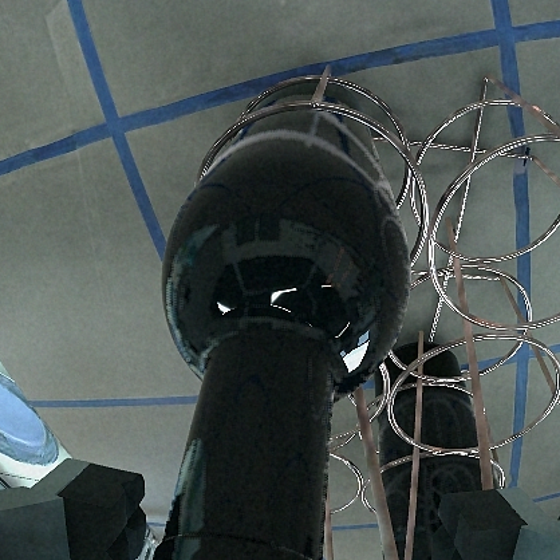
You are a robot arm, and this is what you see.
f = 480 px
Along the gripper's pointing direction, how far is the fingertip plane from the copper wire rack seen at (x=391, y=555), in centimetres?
2.3 cm
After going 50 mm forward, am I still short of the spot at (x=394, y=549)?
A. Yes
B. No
B
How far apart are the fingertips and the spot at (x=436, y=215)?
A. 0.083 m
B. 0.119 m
B
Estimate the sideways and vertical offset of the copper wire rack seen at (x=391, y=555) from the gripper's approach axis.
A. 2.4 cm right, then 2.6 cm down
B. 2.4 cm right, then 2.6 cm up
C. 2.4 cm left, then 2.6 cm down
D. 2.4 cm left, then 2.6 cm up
A
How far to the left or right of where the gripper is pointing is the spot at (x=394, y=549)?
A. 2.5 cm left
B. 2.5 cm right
B
